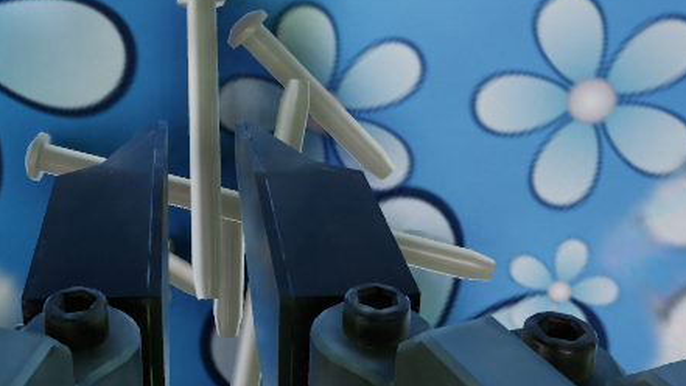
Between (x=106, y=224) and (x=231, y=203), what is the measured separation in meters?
0.05

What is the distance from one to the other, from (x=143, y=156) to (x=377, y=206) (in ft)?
0.10

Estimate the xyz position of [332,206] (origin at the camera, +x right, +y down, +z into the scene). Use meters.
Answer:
(-0.001, 0.001, 0.096)

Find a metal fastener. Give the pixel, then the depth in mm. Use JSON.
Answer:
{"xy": [204, 3], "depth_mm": 140}

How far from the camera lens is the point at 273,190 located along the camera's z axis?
99 millimetres

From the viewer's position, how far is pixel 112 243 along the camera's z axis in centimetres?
8.5

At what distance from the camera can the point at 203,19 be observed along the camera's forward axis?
14.0cm

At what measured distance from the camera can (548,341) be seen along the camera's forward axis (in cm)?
6.9

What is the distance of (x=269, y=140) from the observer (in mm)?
120

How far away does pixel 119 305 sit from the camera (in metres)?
0.08

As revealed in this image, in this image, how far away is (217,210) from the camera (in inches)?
5.40

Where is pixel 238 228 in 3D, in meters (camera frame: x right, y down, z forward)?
(-0.018, 0.006, 0.148)

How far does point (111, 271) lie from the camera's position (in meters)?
0.08

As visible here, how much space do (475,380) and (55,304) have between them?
32 mm
